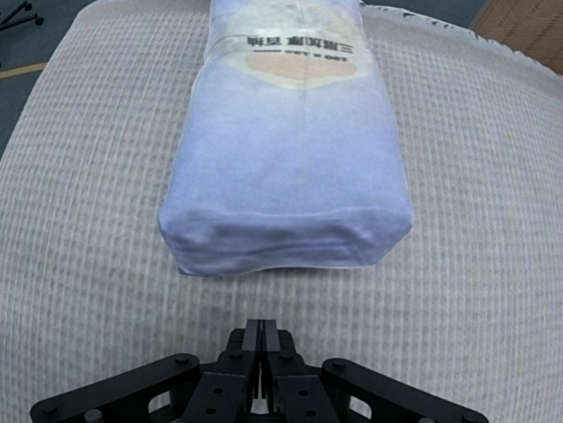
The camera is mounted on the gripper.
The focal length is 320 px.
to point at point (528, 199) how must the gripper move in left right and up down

right 25.9 cm; up 7.9 cm

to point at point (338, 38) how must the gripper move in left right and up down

right 4.1 cm; up 15.5 cm

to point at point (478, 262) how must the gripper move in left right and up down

right 17.5 cm; up 2.2 cm

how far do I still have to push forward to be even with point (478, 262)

approximately 7.6 cm

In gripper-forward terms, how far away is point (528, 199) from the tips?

approximately 10.0 cm

